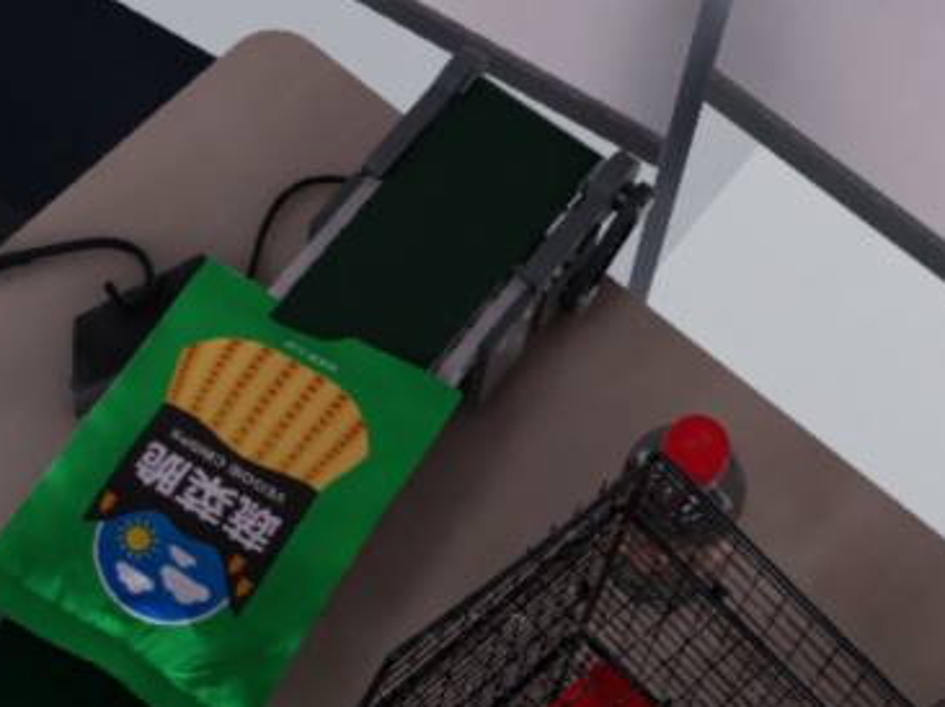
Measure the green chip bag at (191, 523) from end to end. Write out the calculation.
Real size ≈ 19.6 cm
Endpoints: (100, 668), (310, 338)
Size in pixels = sqrt((310 - 100)^2 + (668 - 338)^2) = 391 px
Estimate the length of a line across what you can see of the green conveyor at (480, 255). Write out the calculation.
Real size ≈ 13.8 cm
Endpoints: (353, 171), (572, 317)
Size in pixels = sqrt((572 - 353)^2 + (317 - 171)^2) = 263 px
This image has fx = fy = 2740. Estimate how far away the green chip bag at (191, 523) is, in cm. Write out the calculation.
Depth = focal length * real size / size in pixels = 2740 * 19.6 / 391 = 137.4 cm
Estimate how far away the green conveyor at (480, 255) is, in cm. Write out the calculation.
Depth = focal length * real size / size in pixels = 2740 * 13.8 / 263 = 143.8 cm
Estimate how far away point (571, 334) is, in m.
1.453
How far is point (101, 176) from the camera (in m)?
1.486
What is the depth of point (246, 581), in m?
1.269
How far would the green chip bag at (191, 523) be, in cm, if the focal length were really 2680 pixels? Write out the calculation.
Depth = focal length * real size / size in pixels = 2680 * 19.6 / 391 = 134.3 cm
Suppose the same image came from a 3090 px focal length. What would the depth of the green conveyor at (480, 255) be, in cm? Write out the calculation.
Depth = focal length * real size / size in pixels = 3090 * 13.8 / 263 = 162.1 cm
